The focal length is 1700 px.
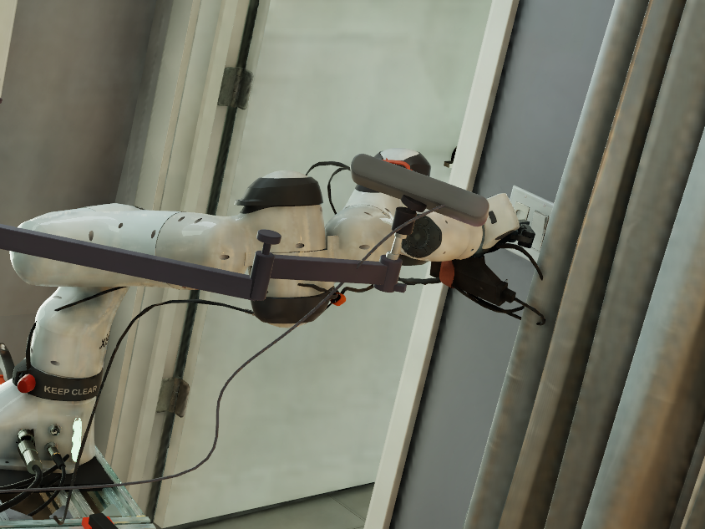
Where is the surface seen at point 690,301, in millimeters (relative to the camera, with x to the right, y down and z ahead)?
(511, 56, 2564)

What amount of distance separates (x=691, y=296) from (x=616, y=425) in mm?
259

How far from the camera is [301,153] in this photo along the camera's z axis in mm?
3935

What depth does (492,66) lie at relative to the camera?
117.97 inches

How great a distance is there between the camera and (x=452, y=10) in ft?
13.466

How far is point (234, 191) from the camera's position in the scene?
383.3 centimetres

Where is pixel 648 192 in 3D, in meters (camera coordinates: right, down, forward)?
(0.464, -0.113, 2.656)

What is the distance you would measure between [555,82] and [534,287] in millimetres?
374

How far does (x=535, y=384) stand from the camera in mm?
2829

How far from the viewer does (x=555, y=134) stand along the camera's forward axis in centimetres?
291.4

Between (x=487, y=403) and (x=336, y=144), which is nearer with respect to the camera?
(x=487, y=403)

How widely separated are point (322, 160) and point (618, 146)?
1426 millimetres

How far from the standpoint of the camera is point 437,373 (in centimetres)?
315.2

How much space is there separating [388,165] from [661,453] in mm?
862

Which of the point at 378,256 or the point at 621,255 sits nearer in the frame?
the point at 378,256

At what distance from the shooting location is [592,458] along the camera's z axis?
2.775m

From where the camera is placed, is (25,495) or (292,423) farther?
(292,423)

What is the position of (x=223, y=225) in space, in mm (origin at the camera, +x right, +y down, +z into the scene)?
(-177, -54, 2337)

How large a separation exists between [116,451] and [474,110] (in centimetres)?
139.5

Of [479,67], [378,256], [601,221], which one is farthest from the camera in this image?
[479,67]

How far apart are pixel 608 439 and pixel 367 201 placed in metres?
0.602

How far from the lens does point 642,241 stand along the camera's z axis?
2.676 meters

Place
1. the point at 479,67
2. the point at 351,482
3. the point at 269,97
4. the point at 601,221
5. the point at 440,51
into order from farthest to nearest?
the point at 351,482 → the point at 440,51 → the point at 269,97 → the point at 479,67 → the point at 601,221
